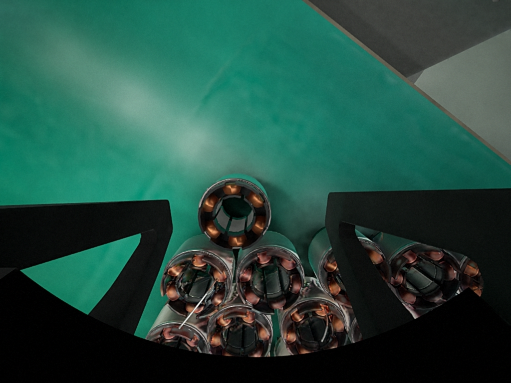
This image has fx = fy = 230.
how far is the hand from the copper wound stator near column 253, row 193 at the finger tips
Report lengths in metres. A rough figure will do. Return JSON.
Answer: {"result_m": 0.04}
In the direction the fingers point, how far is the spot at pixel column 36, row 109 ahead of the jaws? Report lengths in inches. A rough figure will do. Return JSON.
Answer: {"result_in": 3}
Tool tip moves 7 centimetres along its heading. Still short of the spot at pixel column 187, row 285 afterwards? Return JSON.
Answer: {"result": false}
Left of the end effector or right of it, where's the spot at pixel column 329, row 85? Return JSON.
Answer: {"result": "right"}
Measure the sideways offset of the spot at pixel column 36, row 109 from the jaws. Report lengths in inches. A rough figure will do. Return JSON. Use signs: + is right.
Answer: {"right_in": -6}
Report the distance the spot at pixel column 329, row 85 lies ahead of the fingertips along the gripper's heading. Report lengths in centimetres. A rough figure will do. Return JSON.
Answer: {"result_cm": 9}
